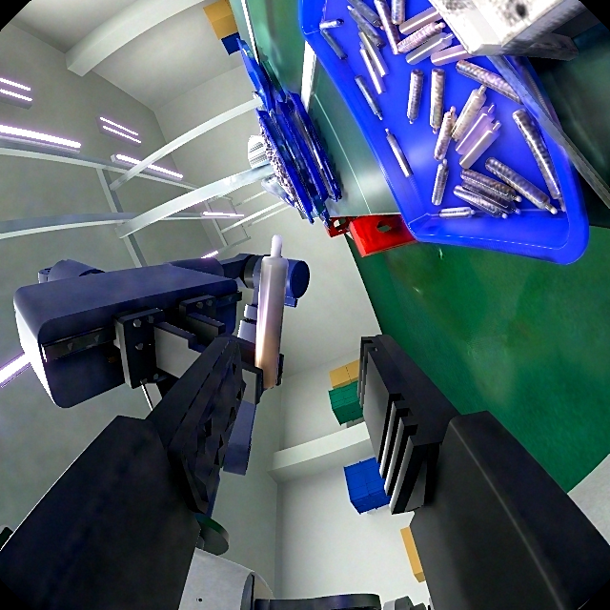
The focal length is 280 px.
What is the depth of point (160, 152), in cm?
132.4
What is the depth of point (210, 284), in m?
0.18
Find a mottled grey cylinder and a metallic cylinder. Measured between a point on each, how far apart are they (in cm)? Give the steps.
Mottled grey cylinder: at (414, 114), depth ≈ 21.1 cm
Metallic cylinder: at (272, 332), depth ≈ 11.2 cm
Offset across the image ≈ 22.3 cm
Depth offset = 21.1 − 11.2 = 9.9 cm
Total distance = √(offset across the image² + depth offset²) = √(22.3² + 9.9²) = 24.4 cm
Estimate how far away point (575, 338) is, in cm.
81.6
